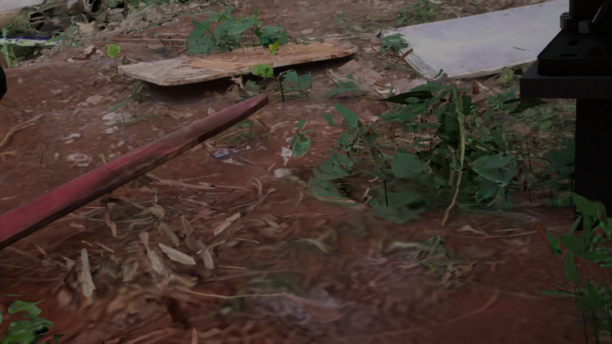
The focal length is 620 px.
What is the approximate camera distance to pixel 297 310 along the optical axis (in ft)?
1.342

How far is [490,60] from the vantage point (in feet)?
3.132

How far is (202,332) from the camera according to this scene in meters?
0.397

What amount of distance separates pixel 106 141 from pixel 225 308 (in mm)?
391

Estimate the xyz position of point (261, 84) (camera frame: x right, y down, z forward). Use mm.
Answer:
(-66, -132, 930)

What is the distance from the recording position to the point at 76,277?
46.1 centimetres

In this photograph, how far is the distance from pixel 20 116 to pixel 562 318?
0.704 metres

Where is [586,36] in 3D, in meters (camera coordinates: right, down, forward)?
(0.184, -0.089, 0.409)

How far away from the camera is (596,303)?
31.7cm

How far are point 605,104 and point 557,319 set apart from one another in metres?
0.158

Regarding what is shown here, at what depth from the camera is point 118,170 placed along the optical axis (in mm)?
539

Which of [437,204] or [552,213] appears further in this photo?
[437,204]

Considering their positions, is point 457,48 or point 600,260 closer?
point 600,260

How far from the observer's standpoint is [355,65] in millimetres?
928

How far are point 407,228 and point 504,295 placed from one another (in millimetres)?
115

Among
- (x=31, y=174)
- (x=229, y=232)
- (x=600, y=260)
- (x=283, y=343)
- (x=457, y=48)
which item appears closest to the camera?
(x=600, y=260)

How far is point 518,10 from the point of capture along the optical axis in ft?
3.720
